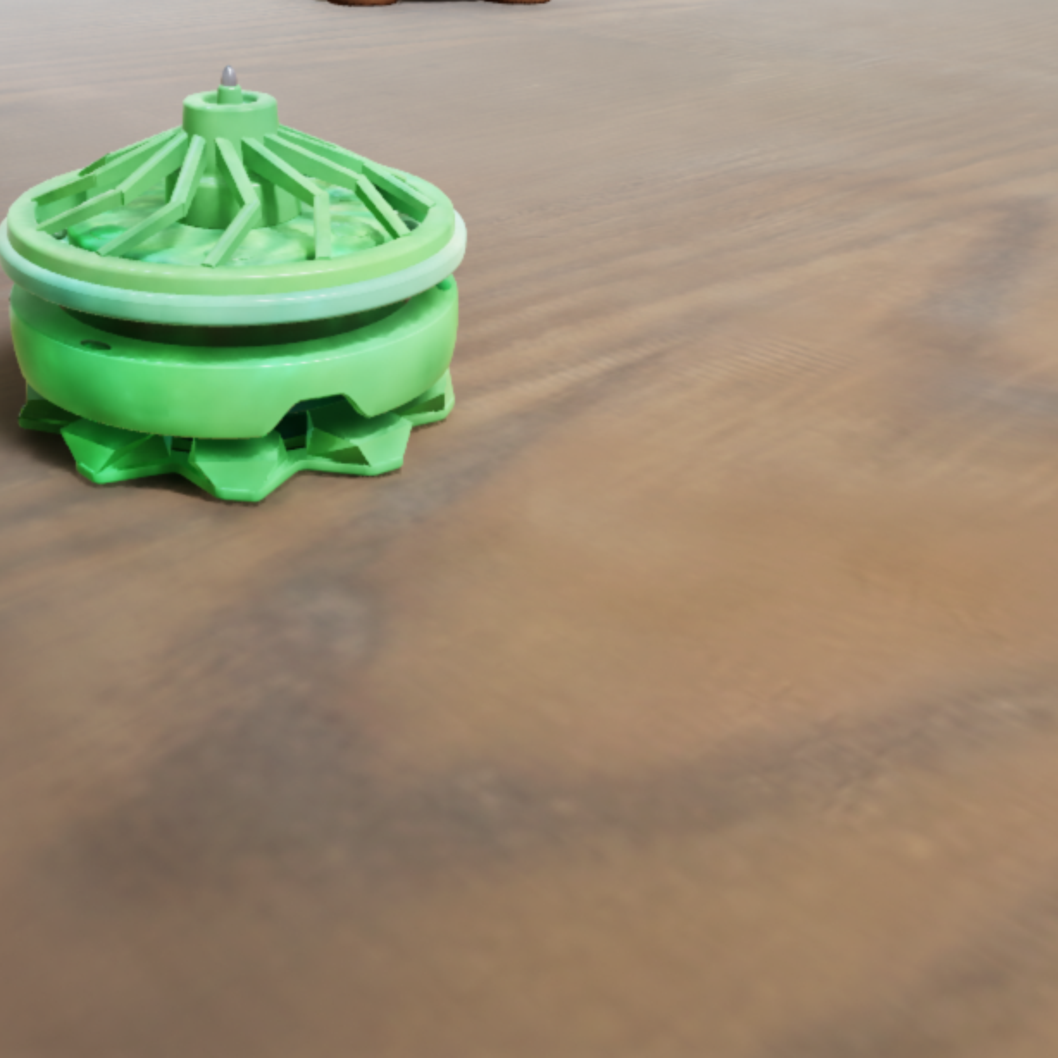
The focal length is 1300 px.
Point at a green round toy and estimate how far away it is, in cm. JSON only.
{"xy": [235, 240], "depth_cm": 12.6}
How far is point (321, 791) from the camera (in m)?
0.095
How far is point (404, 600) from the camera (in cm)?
11.8
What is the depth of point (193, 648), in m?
0.111
